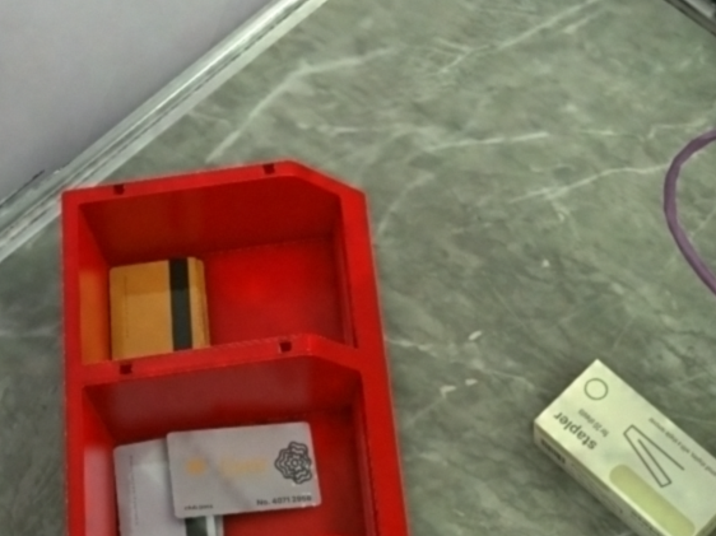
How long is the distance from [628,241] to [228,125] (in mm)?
282

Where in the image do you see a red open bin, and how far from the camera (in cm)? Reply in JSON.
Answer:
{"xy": [120, 408], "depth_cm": 95.3}

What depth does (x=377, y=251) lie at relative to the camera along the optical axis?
1041mm

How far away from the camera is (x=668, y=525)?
900 mm

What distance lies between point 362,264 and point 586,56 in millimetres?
236

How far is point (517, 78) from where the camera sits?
1095 mm

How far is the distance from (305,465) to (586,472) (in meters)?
0.168

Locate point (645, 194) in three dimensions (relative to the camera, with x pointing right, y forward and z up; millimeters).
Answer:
(187, 1043, 48)

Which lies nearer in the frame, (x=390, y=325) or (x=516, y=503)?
(x=516, y=503)

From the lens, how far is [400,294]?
1.024m

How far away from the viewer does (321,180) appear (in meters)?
0.997

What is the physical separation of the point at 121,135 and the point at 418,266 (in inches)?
9.37

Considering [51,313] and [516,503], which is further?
[51,313]

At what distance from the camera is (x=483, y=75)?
3.604 feet

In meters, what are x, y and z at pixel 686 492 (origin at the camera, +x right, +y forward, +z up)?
(0.186, 0.908, -0.128)

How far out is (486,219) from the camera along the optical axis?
3.428 ft

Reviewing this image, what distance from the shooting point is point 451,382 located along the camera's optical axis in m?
0.992
